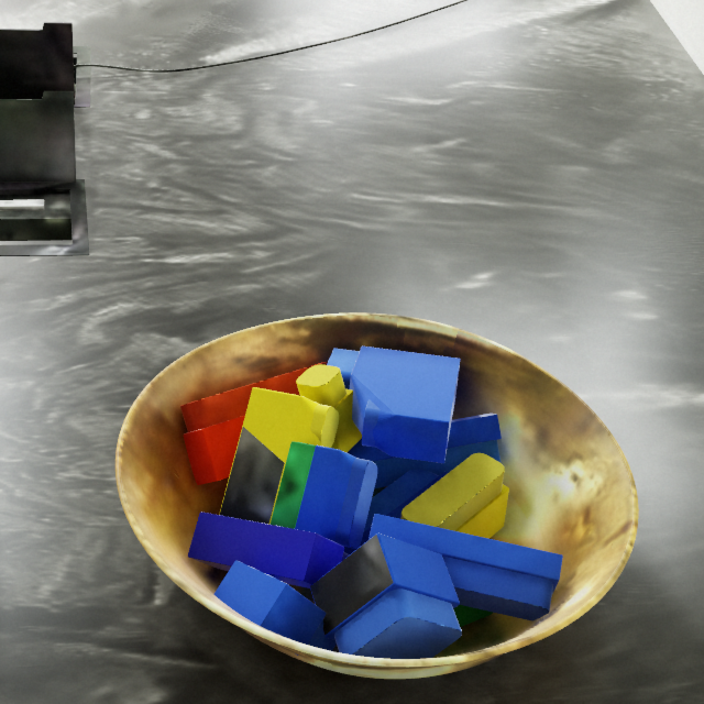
The large blue toy brick near (x=424, y=393) and the surface at (x=536, y=2): distance?
Answer:
I get 3.1ft.
Let me know the depth of the large blue toy brick near (x=424, y=393).
Answer:
Approximately 3.4ft.
The surface at (x=407, y=573) or the surface at (x=498, y=213), farther from camera?
Answer:
Looks like the surface at (x=498, y=213).
Which one is closer up, the surface at (x=583, y=270) or the surface at (x=536, y=2)?
Answer:
That's the surface at (x=583, y=270).
Guess how far the surface at (x=72, y=591) is from the lens.
Answer:
Roughly 3.2ft.
Say the depth of the surface at (x=389, y=197).
Answer:
The depth is 4.7ft.
